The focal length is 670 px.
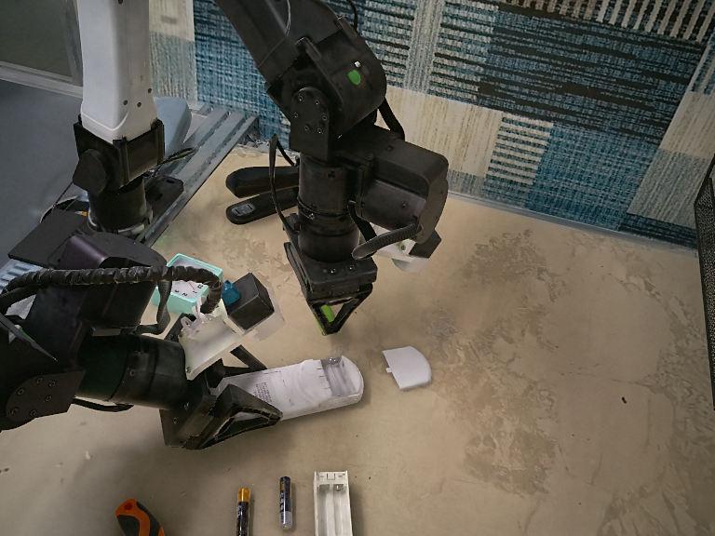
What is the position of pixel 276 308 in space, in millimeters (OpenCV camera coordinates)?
(-68, 34, 554)

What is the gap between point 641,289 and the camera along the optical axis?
817mm

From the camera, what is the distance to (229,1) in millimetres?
505

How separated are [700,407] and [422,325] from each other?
0.298 metres

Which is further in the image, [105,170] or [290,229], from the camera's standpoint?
[105,170]

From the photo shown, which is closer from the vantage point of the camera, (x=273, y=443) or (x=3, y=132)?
(x=273, y=443)

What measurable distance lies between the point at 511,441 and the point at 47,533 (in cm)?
40.9

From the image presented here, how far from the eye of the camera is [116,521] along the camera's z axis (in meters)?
0.541

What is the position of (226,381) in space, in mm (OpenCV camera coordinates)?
(-124, 108, 633)

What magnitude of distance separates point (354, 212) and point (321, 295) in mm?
94

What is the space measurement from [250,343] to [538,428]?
11.86 inches

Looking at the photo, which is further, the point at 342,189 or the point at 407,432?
the point at 407,432

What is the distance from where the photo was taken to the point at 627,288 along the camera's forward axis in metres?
0.816

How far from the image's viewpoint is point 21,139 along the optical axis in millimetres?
933

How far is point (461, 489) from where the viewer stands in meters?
0.591

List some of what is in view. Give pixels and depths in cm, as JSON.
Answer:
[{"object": "white rectangular casing", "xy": [329, 493], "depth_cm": 56.3}, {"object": "black stapler", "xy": [246, 180], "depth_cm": 80.4}]

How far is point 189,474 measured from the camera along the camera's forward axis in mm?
578

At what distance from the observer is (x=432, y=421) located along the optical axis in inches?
25.32
